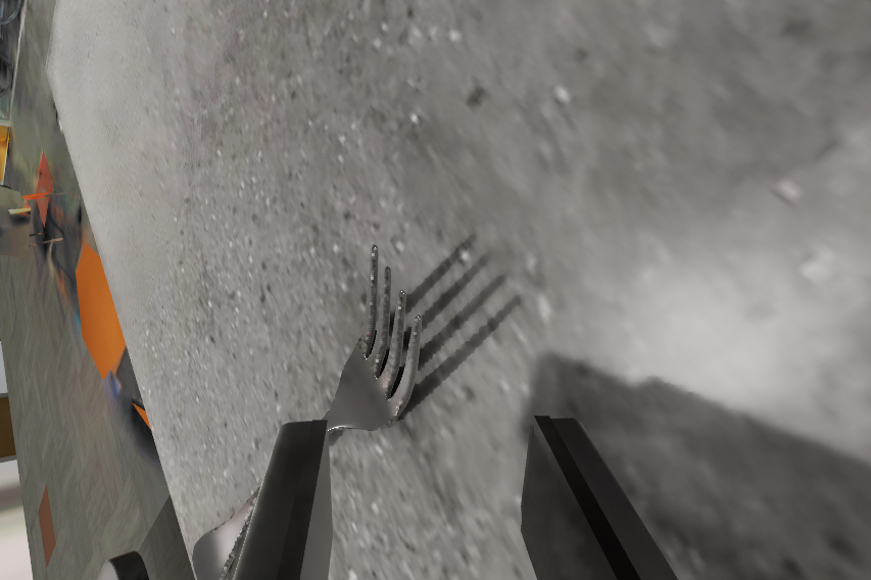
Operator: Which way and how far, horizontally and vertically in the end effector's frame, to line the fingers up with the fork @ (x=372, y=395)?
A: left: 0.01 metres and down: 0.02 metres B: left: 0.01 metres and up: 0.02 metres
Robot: A
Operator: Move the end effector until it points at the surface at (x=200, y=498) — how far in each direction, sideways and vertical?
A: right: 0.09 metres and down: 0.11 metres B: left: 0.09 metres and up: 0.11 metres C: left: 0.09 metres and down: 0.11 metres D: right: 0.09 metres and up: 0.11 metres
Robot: C
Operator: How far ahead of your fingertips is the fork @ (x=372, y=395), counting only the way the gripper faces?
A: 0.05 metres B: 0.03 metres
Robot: A
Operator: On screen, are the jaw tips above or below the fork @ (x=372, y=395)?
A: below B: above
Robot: A
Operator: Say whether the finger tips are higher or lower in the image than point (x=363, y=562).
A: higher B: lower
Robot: A
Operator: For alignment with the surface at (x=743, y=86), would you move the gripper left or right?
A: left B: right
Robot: B
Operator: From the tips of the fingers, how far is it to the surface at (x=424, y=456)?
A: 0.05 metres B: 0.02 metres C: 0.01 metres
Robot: A
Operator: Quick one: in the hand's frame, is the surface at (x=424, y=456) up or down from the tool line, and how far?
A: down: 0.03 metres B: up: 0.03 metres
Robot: A
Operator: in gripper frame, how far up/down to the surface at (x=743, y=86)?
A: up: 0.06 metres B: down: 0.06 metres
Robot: A
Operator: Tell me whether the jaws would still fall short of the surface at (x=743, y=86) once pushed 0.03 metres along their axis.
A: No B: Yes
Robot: A
